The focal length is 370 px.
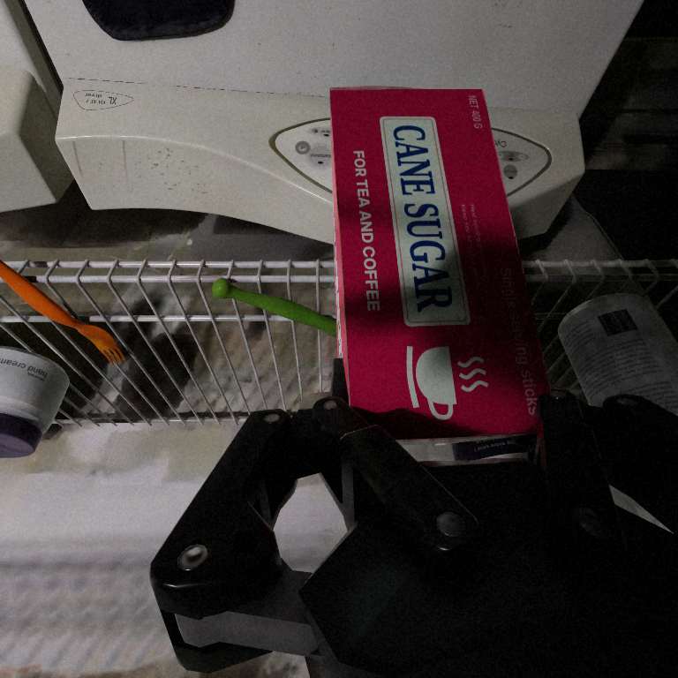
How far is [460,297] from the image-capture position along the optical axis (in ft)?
0.429

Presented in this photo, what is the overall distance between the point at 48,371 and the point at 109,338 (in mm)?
89

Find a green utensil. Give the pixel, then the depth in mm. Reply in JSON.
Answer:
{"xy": [272, 305], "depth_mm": 325}

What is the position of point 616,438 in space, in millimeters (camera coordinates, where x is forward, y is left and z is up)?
(113, -84, -30)

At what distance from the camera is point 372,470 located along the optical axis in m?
0.084

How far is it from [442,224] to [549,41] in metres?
0.480

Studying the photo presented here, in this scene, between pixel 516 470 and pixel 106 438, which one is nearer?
pixel 516 470

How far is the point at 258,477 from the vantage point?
0.311 ft

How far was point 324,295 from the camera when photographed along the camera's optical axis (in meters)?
0.756

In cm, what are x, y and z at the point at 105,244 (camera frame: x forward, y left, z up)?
(82.8, 51.6, 20.8)

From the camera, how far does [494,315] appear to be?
129mm

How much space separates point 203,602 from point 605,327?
37.0 centimetres

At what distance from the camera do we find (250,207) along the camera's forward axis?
0.507 metres

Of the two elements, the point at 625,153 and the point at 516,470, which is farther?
the point at 625,153

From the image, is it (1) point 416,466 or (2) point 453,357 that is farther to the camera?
(2) point 453,357

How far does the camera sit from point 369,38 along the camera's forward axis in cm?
43.7

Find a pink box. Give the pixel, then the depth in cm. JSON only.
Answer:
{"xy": [439, 275], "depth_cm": 13.3}

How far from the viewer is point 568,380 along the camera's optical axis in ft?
2.144

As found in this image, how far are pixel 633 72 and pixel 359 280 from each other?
156.4 centimetres

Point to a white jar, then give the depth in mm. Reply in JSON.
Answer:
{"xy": [41, 387], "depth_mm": 387}
